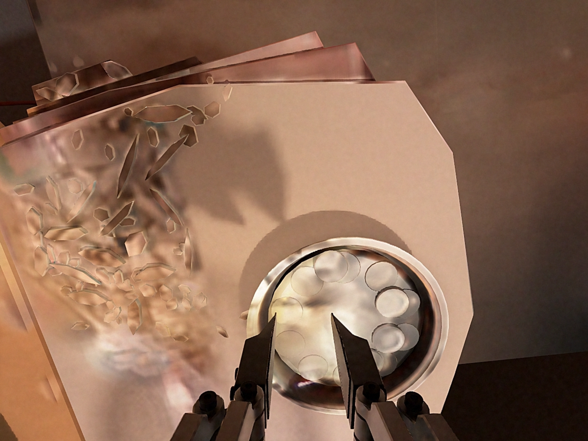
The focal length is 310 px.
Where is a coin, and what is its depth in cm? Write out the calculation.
Position in the image: (336, 268)
Opposite edges: (314, 270), (347, 262)
Size in pixels = √((347 − 314)² + (270 − 262)²) = 34 px
Physical size ≈ 2.5 cm
Depth = focal length × physical size ÷ size in pixels = 310 × 2.5 ÷ 34 = 22.8 cm
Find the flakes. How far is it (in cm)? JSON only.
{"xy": [40, 260], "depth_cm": 24.8}
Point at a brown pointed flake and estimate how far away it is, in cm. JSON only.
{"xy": [106, 258], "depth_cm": 24.6}
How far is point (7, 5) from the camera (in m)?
0.503
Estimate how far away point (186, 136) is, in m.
0.223
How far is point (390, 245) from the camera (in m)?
0.214
